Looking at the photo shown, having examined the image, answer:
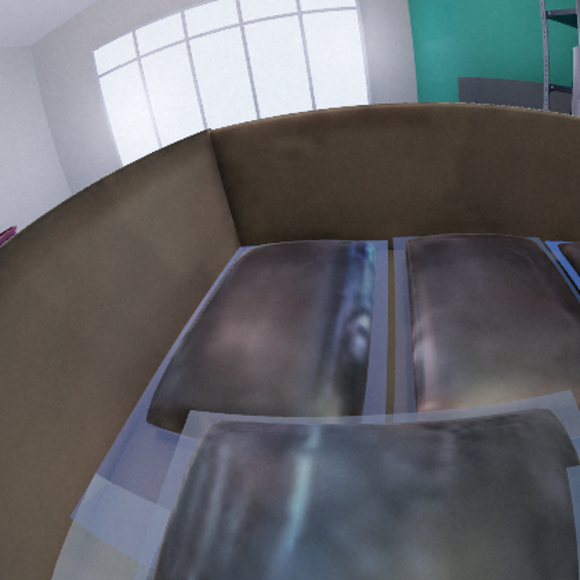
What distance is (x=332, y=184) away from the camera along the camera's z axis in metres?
0.17

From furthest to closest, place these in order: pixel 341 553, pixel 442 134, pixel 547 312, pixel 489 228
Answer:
pixel 489 228, pixel 442 134, pixel 547 312, pixel 341 553

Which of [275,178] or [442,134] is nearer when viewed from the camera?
[442,134]

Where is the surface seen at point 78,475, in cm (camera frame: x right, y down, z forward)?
(-8.0, 6.7, 8.3)

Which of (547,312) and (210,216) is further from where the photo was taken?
(210,216)

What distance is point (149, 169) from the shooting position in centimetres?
12.7

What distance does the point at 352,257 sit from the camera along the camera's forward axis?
149 mm

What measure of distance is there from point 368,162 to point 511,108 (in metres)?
0.09

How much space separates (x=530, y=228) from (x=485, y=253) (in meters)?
0.06

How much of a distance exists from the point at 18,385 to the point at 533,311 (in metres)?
0.18

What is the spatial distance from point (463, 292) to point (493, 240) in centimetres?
5.0

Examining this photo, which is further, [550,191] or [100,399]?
[550,191]

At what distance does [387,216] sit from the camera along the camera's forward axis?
17.2 centimetres

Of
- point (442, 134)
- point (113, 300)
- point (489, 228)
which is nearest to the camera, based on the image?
point (113, 300)

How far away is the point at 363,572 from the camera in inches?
1.23

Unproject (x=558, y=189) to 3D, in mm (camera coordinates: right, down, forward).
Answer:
(154, -59, 127)

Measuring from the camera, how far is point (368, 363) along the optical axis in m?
0.11

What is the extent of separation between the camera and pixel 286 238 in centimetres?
20.0

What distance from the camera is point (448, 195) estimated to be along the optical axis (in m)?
0.15

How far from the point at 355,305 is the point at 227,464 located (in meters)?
0.08

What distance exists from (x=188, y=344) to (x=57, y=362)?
54 mm

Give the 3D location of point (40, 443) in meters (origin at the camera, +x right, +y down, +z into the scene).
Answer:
(-0.084, 0.050, 0.072)

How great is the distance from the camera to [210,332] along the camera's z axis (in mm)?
123
